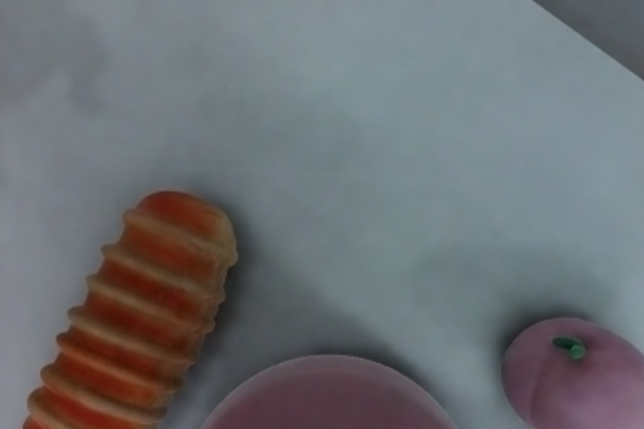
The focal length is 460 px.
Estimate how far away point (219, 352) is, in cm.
24.9
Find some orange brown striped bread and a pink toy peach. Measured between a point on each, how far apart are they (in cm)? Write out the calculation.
Orange brown striped bread: at (166, 320), depth: about 21.1 cm
Pink toy peach: at (562, 384), depth: about 20.4 cm
Difference across the image: about 18.2 cm
Depth difference = 21.1 - 20.4 = 0.7 cm
Straight-line distance = sqrt(difference across the image^2 + depth difference^2) = sqrt(18.2^2 + 0.7^2) = 18.2 cm
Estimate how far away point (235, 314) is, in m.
0.252
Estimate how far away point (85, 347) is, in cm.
20.6
